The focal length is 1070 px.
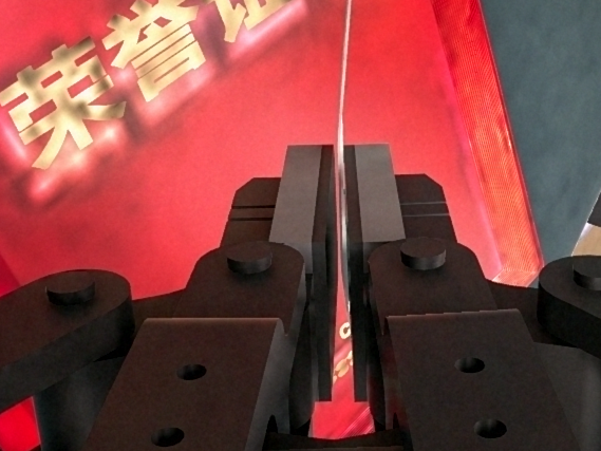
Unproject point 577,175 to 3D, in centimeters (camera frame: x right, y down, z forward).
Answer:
(8.7, -1.6, 33.0)

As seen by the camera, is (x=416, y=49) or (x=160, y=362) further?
(x=416, y=49)

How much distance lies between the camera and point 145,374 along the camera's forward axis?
0.291 feet

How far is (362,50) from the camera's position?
0.790 ft

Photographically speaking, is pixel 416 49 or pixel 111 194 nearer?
pixel 111 194

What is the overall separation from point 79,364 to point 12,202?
0.093m

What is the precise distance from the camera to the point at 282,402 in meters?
0.099

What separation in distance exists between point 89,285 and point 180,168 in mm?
106

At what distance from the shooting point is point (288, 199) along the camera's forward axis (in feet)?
0.449

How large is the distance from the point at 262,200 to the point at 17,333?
4.8 centimetres

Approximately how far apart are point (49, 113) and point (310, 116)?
63mm

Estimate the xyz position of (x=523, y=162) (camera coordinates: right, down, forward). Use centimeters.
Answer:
(6.5, -1.9, 30.9)

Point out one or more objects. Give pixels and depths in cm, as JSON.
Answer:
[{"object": "pale curved strip", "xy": [342, 256], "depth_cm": 15.3}]

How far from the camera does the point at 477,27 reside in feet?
0.873

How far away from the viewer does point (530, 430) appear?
0.078 m

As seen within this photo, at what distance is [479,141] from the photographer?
0.278m

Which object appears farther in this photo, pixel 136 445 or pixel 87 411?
pixel 87 411

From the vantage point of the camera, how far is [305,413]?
12.2cm
